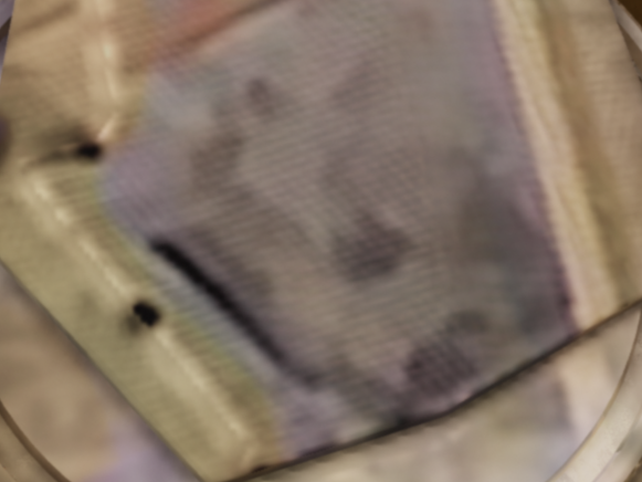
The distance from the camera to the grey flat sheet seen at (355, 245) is 295 mm.
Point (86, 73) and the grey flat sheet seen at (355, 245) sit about 57 mm from each other.
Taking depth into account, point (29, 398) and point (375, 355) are 58 mm apart.
